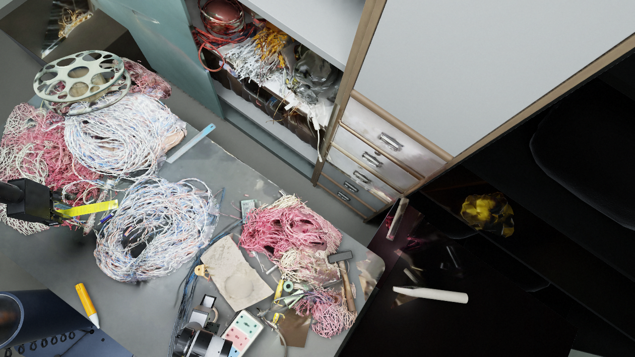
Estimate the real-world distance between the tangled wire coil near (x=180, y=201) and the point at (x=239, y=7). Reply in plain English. Best guess: 85.1 cm.
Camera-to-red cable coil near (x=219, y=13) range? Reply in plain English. Maybe 133.4 cm.
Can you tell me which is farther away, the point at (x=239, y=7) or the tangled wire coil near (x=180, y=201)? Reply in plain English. Farther: the point at (x=239, y=7)
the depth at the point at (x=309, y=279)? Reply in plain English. Roughly 110.1 cm from the viewpoint.
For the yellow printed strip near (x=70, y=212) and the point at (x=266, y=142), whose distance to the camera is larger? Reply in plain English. I'd go with the point at (x=266, y=142).
